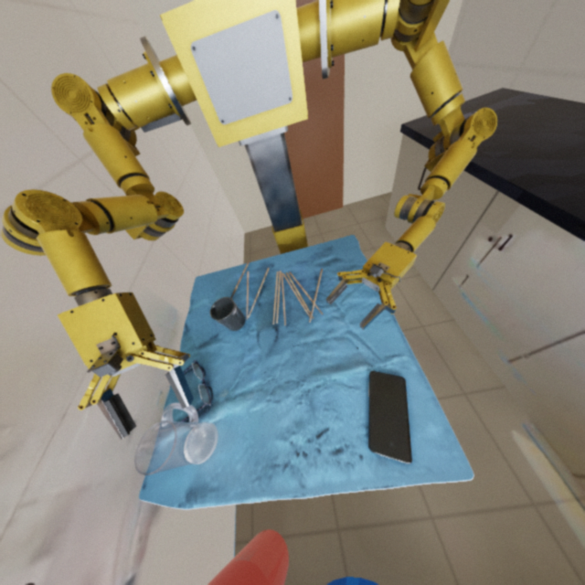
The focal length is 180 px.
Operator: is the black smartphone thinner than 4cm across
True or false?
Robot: false
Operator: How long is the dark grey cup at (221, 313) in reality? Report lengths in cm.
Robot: 12.2cm
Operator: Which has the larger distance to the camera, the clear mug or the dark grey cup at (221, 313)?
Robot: the dark grey cup
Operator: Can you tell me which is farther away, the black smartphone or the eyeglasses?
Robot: the eyeglasses
